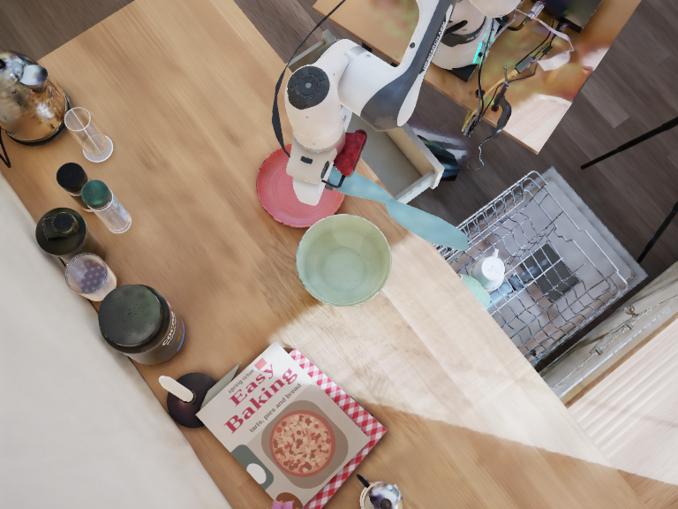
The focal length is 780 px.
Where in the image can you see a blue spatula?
(405, 212)

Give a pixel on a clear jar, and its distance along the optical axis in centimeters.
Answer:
(110,219), 159.4 centimeters

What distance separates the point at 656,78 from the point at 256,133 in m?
1.751

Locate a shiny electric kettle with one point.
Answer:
[39, 95]

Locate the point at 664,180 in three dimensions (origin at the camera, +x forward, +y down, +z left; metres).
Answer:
(2.723, -0.257, -1.135)

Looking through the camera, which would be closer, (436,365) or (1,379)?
(1,379)

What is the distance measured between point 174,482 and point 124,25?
1.121 meters

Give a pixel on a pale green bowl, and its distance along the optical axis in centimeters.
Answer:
(327, 267), 166.5 centimeters

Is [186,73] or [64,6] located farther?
[64,6]

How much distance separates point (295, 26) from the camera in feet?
9.344

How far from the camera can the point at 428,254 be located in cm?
168.9

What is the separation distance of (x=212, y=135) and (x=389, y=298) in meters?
0.539

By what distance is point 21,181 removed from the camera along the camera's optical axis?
1712 mm

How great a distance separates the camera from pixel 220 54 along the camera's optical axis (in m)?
1.803

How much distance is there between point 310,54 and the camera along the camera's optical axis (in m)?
1.934

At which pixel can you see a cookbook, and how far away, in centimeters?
[261,413], 156.6 centimeters

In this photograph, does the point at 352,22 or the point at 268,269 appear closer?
the point at 268,269

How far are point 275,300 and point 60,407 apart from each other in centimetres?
84.2

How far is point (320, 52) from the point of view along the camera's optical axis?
127.3 centimetres

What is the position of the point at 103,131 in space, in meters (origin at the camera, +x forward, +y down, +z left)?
(1.747, -0.276, 0.527)

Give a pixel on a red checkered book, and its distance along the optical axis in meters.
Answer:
(320,499), 1.531 meters

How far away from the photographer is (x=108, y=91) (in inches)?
69.78

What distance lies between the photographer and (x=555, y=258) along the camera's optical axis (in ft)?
7.655
